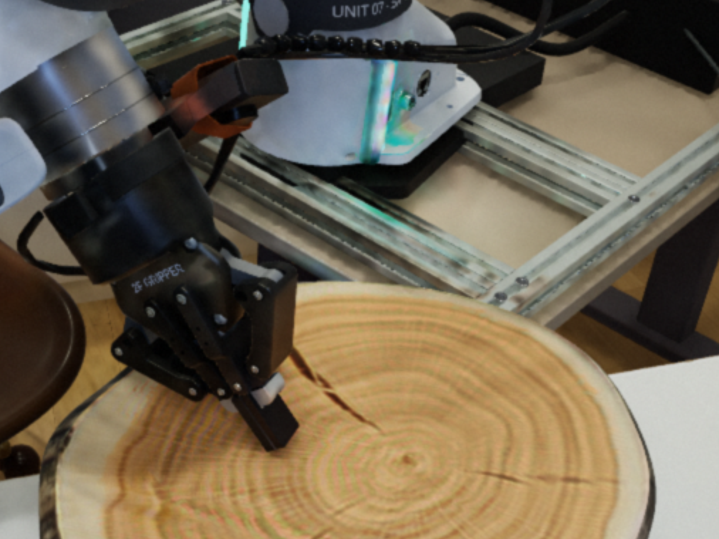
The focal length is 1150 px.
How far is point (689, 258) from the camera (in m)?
1.865
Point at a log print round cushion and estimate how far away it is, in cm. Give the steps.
Location: (405, 519)
Opposite edges: (40, 534), (649, 534)
Size in the image = 649 - 40 = 609 px
True size ≈ 32.0 cm
Depth = focal length × true size / size in the image = 1150 × 32.0 / 609 = 60.4 cm
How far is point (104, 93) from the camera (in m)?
0.543
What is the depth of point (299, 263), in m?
0.936
